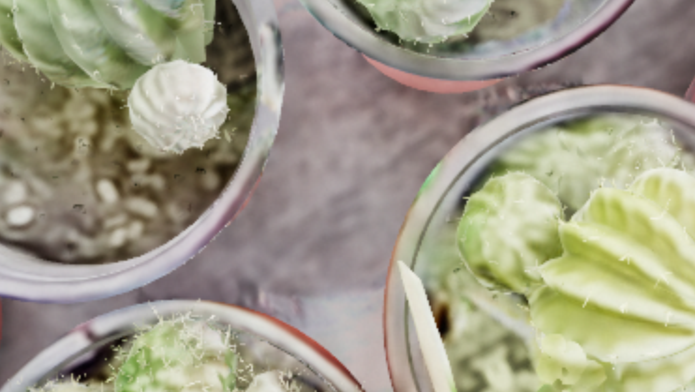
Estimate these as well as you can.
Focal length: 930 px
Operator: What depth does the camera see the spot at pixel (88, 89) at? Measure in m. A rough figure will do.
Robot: about 0.27 meters
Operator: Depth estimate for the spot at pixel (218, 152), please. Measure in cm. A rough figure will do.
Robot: about 27 centimeters
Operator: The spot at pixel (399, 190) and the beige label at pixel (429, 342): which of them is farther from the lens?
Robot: the spot at pixel (399, 190)
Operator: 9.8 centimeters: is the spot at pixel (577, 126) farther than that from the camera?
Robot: yes
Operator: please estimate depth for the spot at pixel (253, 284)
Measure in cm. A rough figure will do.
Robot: about 33 centimeters
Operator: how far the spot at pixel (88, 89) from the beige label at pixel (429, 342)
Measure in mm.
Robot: about 125 millimeters
